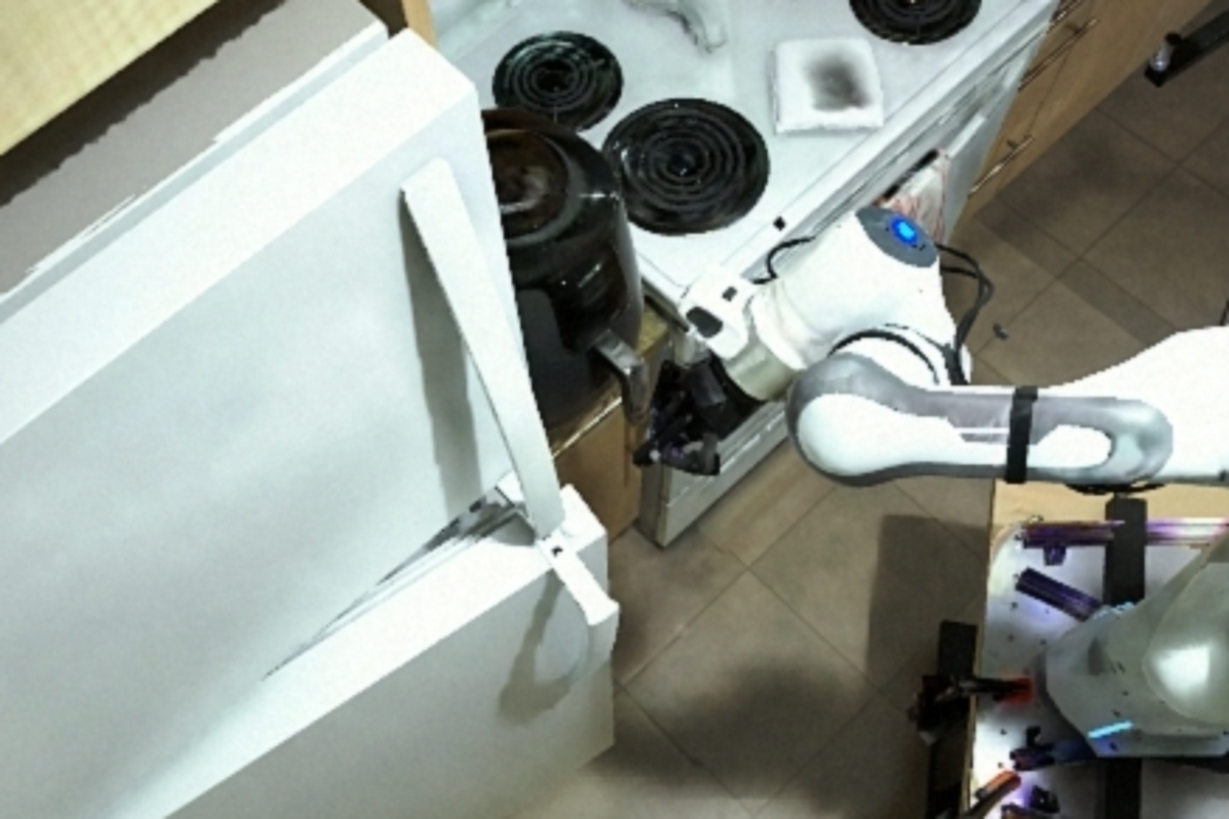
(1) Hey, how wide's the white rectangular pouch?
Solution: Around 144mm, I'd say.
(2) Now determine: the fridge door located at <338, 291> or the white rectangular pouch, which is farther from the camera?
Solution: It's the white rectangular pouch.
(3) Measure the white rectangular pouch located at <822, 74> to the fridge door located at <338, 291>, straight line.
Solution: Looks like 1119mm.
